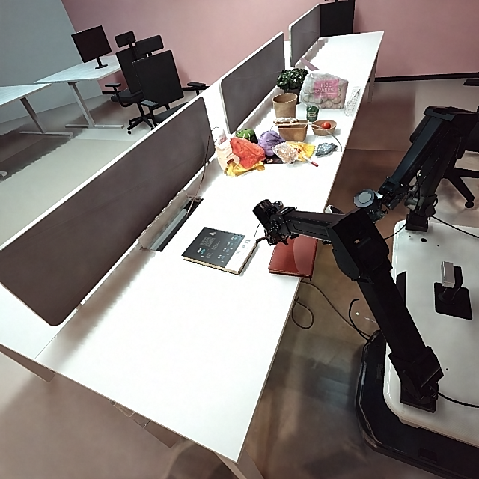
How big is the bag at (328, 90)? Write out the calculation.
True size ≈ 29.0 cm
Edge pixels: (301, 86), (346, 94)
Size in pixels = √((346 − 301)² + (94 − 86)²) = 46 px
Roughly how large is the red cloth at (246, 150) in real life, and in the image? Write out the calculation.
True size ≈ 16.0 cm
Edge pixels: (239, 137), (255, 164)
Size in pixels = √((255 − 239)² + (164 − 137)²) = 31 px
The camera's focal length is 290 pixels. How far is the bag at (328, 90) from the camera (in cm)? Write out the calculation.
Depth = focal length × true size / size in pixels = 290 × 29.0 / 46 = 182.8 cm
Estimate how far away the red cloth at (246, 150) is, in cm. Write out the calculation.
Depth = focal length × true size / size in pixels = 290 × 16.0 / 31 = 149.7 cm
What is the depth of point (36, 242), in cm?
85.3
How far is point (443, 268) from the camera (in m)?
0.780
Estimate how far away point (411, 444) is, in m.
1.097
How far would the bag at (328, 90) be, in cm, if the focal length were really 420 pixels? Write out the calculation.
Depth = focal length × true size / size in pixels = 420 × 29.0 / 46 = 264.8 cm
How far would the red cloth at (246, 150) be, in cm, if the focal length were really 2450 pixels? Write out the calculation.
Depth = focal length × true size / size in pixels = 2450 × 16.0 / 31 = 1264.5 cm
